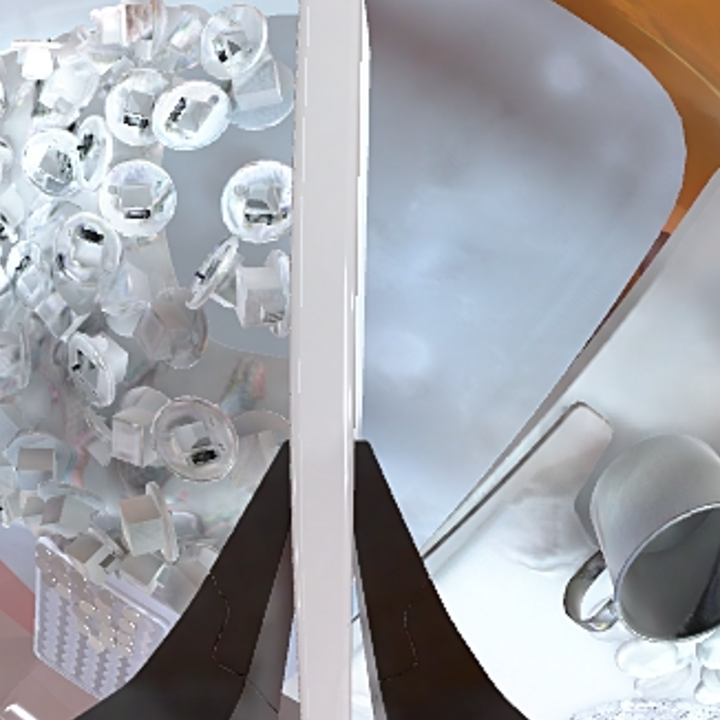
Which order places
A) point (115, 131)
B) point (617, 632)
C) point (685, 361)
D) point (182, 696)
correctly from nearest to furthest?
point (182, 696) < point (115, 131) < point (685, 361) < point (617, 632)

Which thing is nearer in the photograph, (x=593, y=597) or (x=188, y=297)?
(x=188, y=297)

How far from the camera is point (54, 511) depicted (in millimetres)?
219

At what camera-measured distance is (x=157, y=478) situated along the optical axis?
221 millimetres

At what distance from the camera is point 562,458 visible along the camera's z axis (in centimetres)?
30.1

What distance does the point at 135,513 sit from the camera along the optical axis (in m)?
0.203

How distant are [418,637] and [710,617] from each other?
0.879 feet

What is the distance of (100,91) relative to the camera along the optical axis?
0.723 feet

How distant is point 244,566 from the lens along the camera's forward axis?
0.088 meters

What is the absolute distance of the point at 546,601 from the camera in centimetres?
33.7

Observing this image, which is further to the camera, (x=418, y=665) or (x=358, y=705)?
(x=358, y=705)

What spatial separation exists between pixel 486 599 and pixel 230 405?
0.726 ft

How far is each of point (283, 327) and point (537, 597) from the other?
0.251 meters

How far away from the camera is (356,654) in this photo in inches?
14.83

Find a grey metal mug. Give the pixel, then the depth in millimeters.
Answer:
(696, 542), 301 millimeters

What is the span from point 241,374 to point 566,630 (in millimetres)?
281

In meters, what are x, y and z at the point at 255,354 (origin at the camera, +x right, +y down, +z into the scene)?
(-0.043, -0.002, 0.233)

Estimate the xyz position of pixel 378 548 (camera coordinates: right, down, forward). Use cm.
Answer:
(0.3, 3.1, 9.2)

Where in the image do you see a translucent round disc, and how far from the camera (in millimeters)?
(62, 506), 217 millimeters
